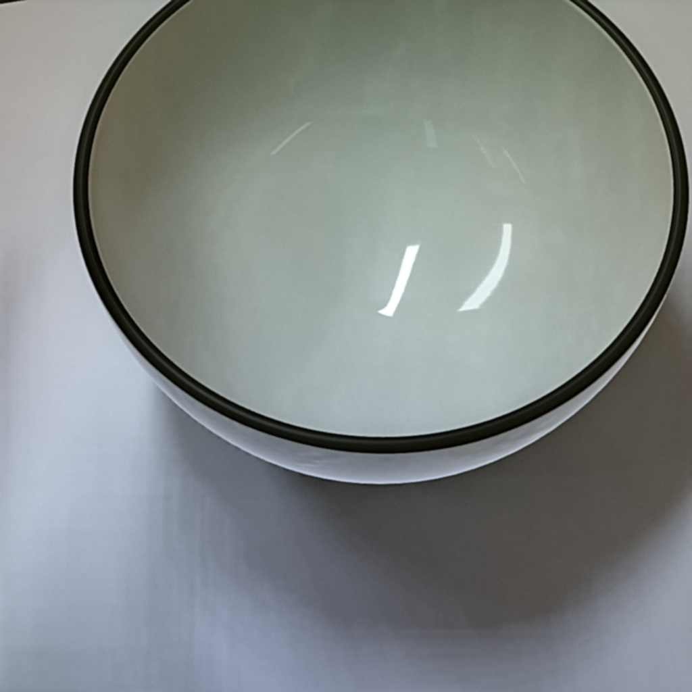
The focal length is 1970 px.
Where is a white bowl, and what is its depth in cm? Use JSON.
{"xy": [306, 185], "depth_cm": 41.5}
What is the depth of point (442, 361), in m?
0.401
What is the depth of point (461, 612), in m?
0.389
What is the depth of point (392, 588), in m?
0.391
